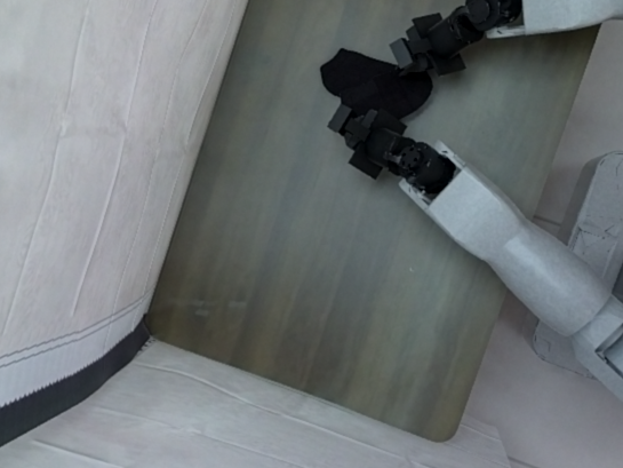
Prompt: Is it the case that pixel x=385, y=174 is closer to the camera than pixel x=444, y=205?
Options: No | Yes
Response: No

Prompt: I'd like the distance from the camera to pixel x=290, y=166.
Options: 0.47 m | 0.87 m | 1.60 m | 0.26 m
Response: 1.60 m

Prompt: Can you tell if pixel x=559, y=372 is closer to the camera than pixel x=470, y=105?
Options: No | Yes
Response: No

